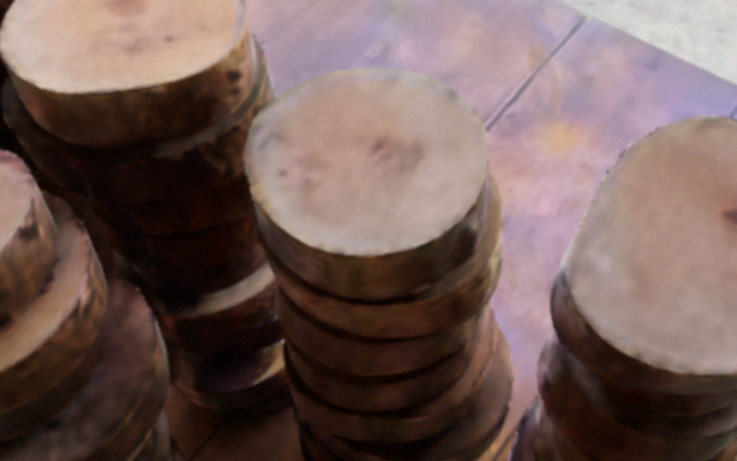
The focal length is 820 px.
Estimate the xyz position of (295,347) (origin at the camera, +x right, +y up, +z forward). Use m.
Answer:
(-0.021, -0.034, 0.239)

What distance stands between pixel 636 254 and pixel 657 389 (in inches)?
1.24

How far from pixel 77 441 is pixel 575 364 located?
136 mm

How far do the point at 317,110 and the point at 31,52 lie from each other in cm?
7.6

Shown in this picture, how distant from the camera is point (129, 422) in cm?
23.4

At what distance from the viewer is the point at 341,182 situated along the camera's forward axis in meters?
0.199

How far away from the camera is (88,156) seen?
227 millimetres

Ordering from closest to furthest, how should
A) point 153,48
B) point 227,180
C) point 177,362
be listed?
point 153,48
point 227,180
point 177,362

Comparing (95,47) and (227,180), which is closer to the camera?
(95,47)

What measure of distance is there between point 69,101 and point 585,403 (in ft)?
0.498

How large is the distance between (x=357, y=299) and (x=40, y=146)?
0.096 m

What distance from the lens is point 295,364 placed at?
0.250 m

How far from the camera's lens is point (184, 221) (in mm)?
253

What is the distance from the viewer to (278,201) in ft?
0.648

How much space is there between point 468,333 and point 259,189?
2.94 inches

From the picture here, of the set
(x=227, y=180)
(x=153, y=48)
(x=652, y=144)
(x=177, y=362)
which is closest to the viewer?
(x=652, y=144)

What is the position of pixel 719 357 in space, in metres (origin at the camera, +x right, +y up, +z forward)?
(0.076, -0.027, 0.170)

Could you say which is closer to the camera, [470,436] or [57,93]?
[57,93]

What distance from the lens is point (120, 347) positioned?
24.5 cm

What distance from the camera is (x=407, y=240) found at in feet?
0.618

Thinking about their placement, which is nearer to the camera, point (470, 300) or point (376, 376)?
point (470, 300)

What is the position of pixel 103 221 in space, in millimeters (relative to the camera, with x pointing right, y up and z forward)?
(-81, 2, 263)

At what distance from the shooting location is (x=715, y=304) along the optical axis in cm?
17.7
